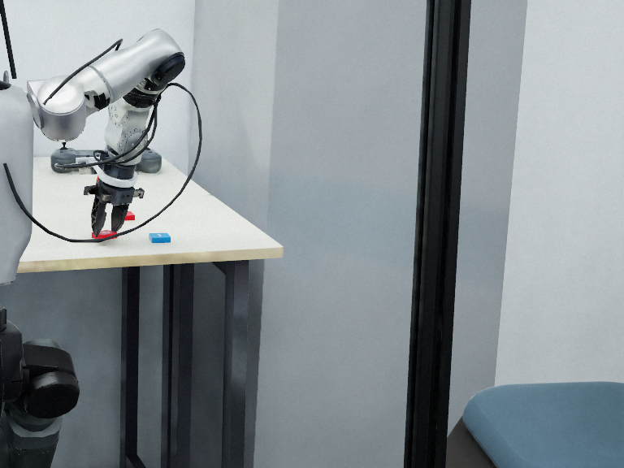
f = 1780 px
[INFO] depth of the spot at (x=575, y=84): 3.99 m
[INFO] farther target (the spot at (x=597, y=451), the spot at (x=231, y=187)): the spot at (x=231, y=187)
[INFO] the spot at (x=476, y=235) depth: 3.41 m
